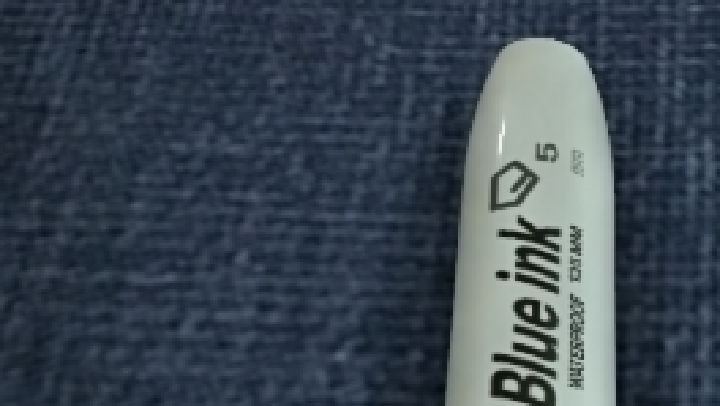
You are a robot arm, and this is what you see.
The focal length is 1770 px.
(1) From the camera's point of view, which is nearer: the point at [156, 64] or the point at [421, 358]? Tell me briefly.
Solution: Closer: the point at [421, 358]
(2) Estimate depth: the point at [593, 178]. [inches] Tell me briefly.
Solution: Its depth is about 9.1 inches.
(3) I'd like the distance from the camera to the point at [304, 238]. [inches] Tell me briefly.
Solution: Around 9.8 inches.
